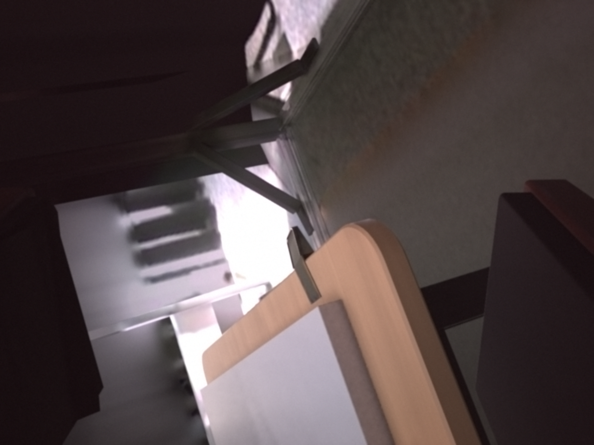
The depth at the spot at pixel [230, 430] is 75 cm.
Given the spot at pixel [500, 351] and the spot at pixel [410, 370], the farther one from the lens is the spot at pixel [410, 370].
The spot at pixel [330, 382] appears at a camera distance of 44 cm.
The distance from the camera to the spot at pixel [266, 349] exceeds that to the spot at pixel [496, 427] by 49 cm.
The actual distance between the spot at pixel [500, 351] and the spot at pixel [261, 303] is close to 55 cm.
The 3D distance between the spot at pixel [330, 382] and the spot at pixel [496, 427] comes to 38 cm.
The distance between the lens and the spot at pixel [261, 303] is 60 cm.
